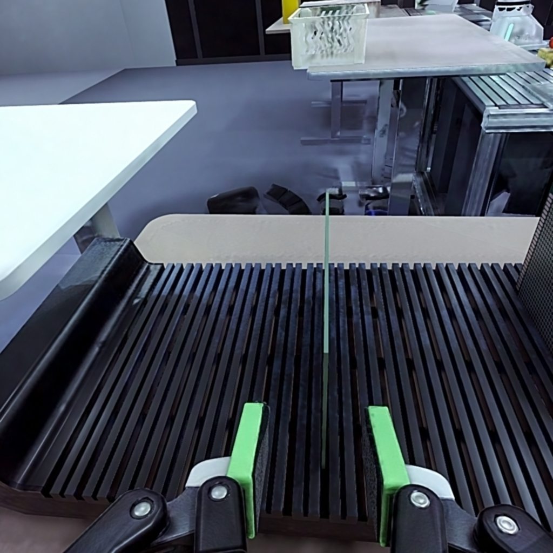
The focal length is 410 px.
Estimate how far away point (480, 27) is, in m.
1.519
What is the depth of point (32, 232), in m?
0.424
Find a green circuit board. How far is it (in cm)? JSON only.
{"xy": [326, 337], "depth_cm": 14.4}
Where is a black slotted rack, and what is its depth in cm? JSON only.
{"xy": [120, 350], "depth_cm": 25.6}
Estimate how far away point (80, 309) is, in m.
0.249
